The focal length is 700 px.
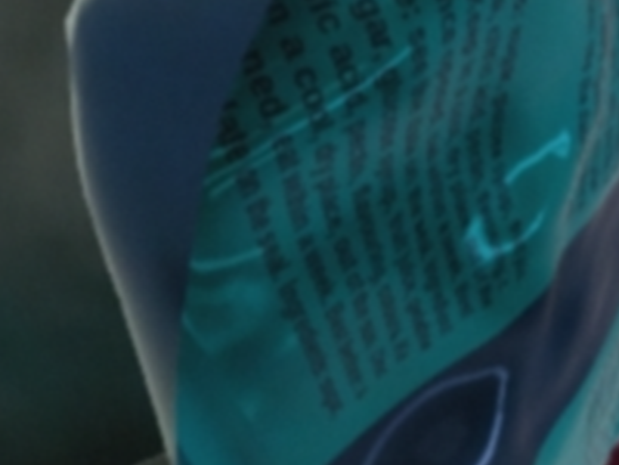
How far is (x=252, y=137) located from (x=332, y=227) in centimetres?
1.7

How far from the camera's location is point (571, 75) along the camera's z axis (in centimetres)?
7.9

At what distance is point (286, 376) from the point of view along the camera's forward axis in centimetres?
8.0

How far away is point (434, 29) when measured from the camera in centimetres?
5.8

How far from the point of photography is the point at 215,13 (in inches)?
1.90

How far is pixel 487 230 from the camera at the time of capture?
0.088 metres

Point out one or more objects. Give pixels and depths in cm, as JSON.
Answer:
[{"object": "blue candy bag", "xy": [456, 94], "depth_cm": 6.9}]

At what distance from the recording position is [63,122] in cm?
9.2

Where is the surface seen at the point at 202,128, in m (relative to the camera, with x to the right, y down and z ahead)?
(-0.005, -0.007, 0.047)

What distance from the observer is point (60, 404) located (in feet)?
0.354

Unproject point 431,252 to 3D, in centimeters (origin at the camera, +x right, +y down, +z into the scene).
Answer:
(1.5, 0.2, 8.5)

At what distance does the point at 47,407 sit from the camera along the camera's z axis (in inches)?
4.19
